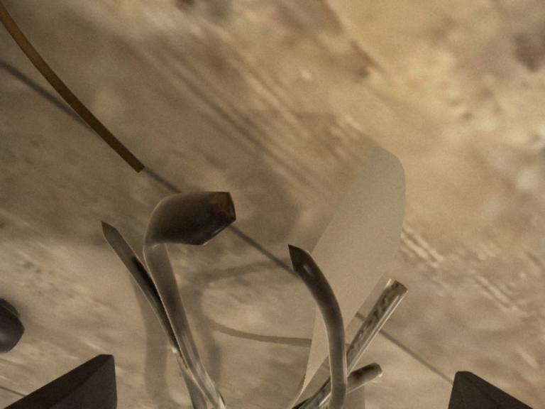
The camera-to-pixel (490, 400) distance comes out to 9.2 centimeters.
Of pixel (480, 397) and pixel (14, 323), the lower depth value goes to pixel (480, 397).
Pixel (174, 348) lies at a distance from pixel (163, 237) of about 7.9 centimeters.
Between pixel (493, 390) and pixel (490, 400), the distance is 0.5 centimeters.
